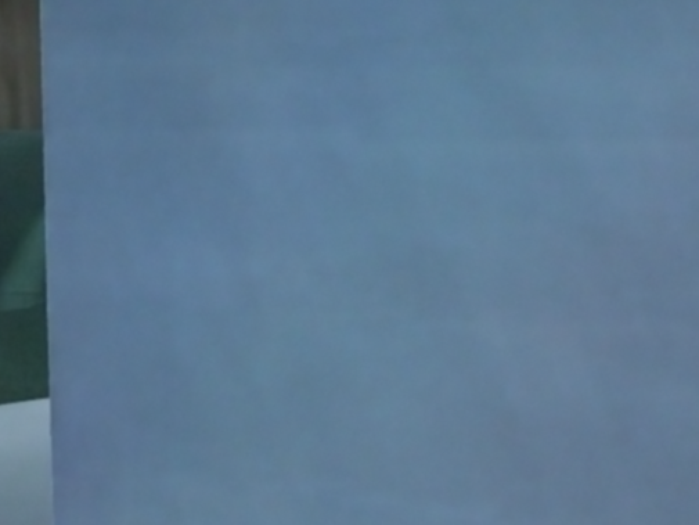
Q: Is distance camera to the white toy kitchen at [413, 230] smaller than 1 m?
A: Yep.
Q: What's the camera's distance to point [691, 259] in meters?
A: 0.730
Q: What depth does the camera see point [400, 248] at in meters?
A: 0.754
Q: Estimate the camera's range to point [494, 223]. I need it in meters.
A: 0.744
